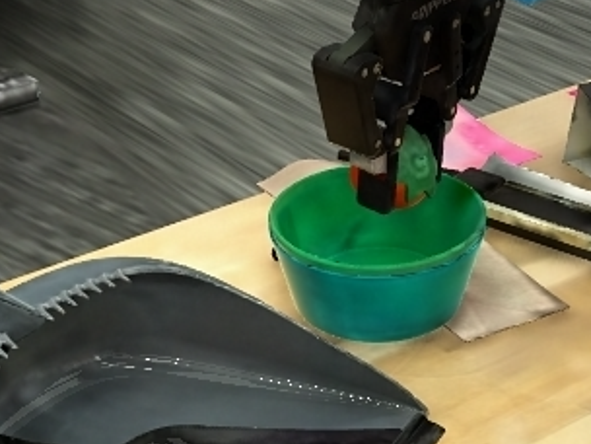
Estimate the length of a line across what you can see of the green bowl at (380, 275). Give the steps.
Actual size ≈ 10.8 cm
Opposite edges: (274, 247), (474, 263)
Apparent size = √((474 - 274)² + (263 - 247)²) = 201 px
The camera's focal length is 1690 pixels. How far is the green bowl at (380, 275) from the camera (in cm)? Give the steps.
Distance from the camera = focal length · actual size / apparent size = 1690 · 10.8 / 201 = 90.8 cm
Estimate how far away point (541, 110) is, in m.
1.18
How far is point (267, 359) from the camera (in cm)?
87.4
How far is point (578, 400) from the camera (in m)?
0.87
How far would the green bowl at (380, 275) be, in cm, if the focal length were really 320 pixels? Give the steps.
Distance from the camera = focal length · actual size / apparent size = 320 · 10.8 / 201 = 17.2 cm
